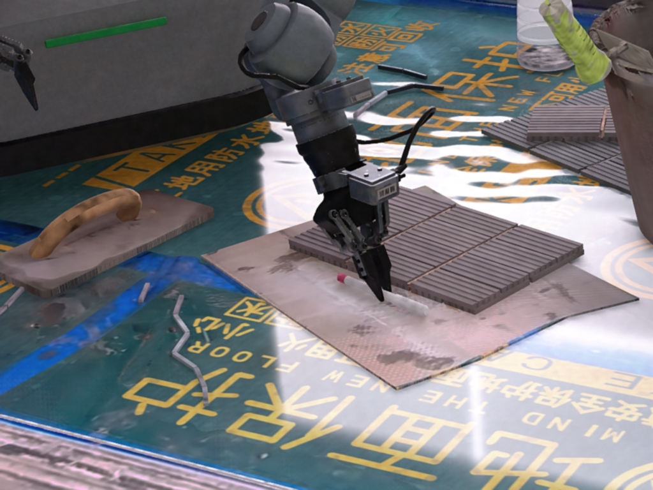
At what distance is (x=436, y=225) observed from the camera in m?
2.501

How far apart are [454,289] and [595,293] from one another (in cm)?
15.8

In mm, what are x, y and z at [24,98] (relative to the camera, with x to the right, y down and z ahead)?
(-379, -184, 2614)

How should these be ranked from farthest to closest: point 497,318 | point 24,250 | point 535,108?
1. point 535,108
2. point 24,250
3. point 497,318

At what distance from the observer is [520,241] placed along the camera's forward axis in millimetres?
2445

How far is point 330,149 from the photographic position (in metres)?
2.307

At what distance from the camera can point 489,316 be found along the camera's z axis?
2.304m

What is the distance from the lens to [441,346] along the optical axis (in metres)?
2.248

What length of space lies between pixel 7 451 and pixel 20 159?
0.631 m

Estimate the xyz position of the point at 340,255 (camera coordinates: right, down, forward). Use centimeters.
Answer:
(1.7, 1.2, 244.5)

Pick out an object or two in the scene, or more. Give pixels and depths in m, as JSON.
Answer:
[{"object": "plastering float", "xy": [101, 224], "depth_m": 2.595}, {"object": "green tool handle", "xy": [565, 27], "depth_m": 2.239}, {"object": "flat pinkish-beige board", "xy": [301, 293], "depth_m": 2.391}]

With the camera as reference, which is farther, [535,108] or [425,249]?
[535,108]

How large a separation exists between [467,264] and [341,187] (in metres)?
0.187

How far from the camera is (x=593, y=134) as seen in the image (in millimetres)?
2723

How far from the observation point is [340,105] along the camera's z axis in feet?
7.419

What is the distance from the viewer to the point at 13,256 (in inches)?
99.59

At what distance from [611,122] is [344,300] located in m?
0.568

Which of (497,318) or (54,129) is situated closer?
(497,318)
